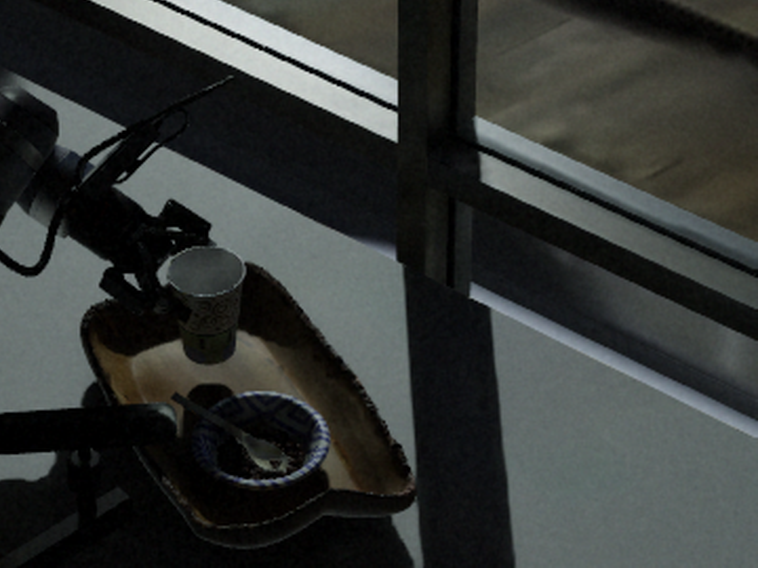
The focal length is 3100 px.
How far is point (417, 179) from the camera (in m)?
3.773
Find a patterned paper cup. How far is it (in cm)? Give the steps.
Pixel: (215, 327)
Edge pixels: (206, 246), (206, 365)
Size in the image = 365 - 246 = 119 px
True size ≈ 13.3 cm
Depth = focal length · true size / size in the image = 3100 · 13.3 / 119 = 346.5 cm
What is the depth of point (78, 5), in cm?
405.4
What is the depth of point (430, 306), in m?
3.611
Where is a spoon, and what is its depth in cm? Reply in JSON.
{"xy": [264, 449], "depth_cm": 339.9}
